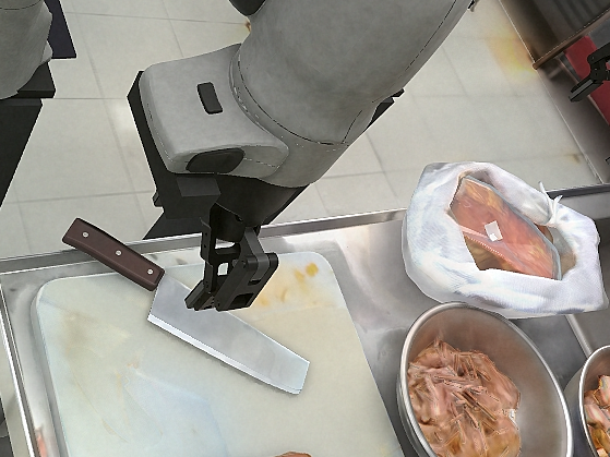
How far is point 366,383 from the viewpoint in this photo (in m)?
0.919

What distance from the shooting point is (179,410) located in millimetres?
773

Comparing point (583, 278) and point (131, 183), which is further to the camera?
point (131, 183)

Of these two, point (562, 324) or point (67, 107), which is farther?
point (67, 107)

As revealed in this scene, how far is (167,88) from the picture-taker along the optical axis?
1.335 feet

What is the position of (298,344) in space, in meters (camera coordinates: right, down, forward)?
(-0.008, 0.140, 0.893)

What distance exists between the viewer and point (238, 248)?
0.530 meters

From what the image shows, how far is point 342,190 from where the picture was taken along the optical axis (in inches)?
90.96

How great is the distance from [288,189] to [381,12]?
15.2 centimetres

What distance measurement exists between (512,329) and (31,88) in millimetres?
704

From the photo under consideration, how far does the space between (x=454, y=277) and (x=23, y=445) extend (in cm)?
56.3

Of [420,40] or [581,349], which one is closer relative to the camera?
[420,40]

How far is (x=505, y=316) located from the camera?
1036 mm

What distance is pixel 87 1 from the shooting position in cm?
213.1

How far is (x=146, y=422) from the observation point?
2.456 feet

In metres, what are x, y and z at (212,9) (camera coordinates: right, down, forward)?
(-0.305, -0.721, 2.395)

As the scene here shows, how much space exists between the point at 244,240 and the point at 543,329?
82.3 cm

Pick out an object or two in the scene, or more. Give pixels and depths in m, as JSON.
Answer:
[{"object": "white plastic bag", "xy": [432, 219], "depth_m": 1.006}, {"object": "steel cleaver", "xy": [170, 304], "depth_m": 0.817}]
